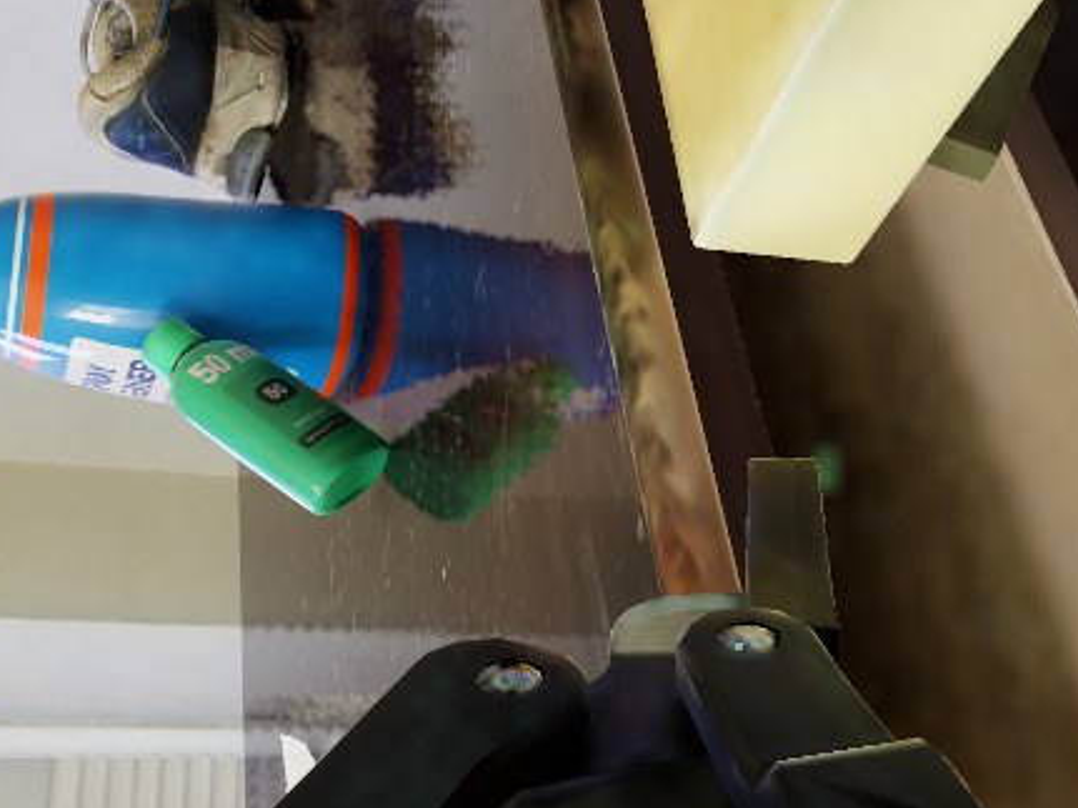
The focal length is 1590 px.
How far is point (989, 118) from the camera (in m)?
0.267
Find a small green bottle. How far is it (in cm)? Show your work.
Pixel: (228, 396)
Edges: (180, 355), (367, 489)
Span in the image = √((367 - 180)² + (489 - 355)²) = 230 px
Actual span ≈ 8.3 cm
Distance from the camera = focal length · actual span / span in the image = 1590 · 8.3 / 230 = 57.4 cm
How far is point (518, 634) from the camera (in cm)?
42.2
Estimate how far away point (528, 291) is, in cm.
44.2
